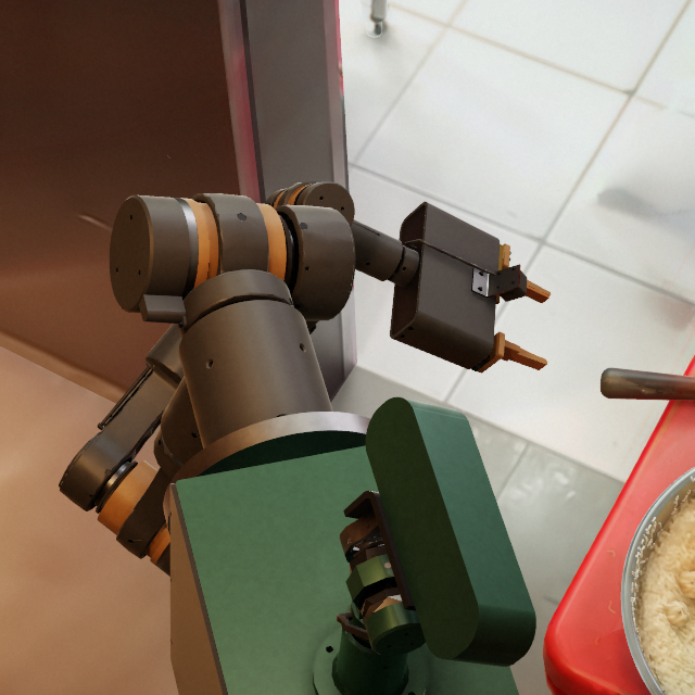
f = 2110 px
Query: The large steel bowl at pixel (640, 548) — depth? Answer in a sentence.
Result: The distance from the camera to the large steel bowl at pixel (640, 548) comes out to 6.3 ft.
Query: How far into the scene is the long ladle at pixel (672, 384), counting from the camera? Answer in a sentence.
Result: The long ladle at pixel (672, 384) lies at roughly 7.0 ft from the camera.
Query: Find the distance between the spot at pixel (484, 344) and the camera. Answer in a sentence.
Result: Along the camera's viewing axis, the spot at pixel (484, 344) is 6.5 ft out.
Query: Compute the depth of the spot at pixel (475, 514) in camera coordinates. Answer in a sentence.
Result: The spot at pixel (475, 514) has a depth from the camera of 3.6 ft.
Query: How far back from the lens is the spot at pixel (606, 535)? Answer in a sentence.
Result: The camera is separated from the spot at pixel (606, 535) by 6.8 ft.
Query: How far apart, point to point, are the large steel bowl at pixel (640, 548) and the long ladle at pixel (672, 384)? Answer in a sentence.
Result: Measured in 3D, the distance from the large steel bowl at pixel (640, 548) to the long ladle at pixel (672, 384) is 0.9 ft.
